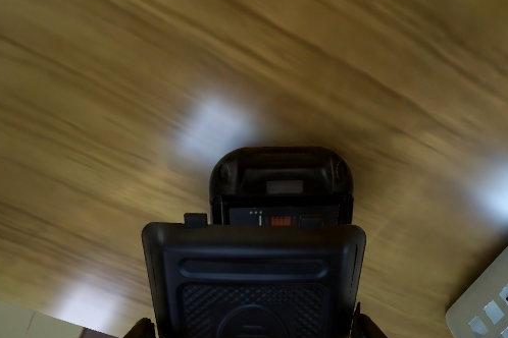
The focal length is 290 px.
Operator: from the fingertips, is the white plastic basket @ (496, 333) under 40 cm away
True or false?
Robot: True
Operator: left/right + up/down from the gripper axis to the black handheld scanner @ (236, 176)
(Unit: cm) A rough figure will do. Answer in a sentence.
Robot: The sideways and vertical offset from the gripper's axis to the black handheld scanner @ (236, 176) is 1 cm left and 3 cm up.
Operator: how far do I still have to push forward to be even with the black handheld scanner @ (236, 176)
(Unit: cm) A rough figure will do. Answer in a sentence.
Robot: Moving straight along its axis, the tool tip reaches the level of the black handheld scanner @ (236, 176) after 4 cm.
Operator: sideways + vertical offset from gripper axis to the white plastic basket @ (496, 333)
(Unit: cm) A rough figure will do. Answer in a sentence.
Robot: The in-plane displacement from the gripper axis to the white plastic basket @ (496, 333) amounts to 12 cm right and 6 cm down.
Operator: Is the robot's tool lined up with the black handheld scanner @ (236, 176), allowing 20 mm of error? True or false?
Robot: False
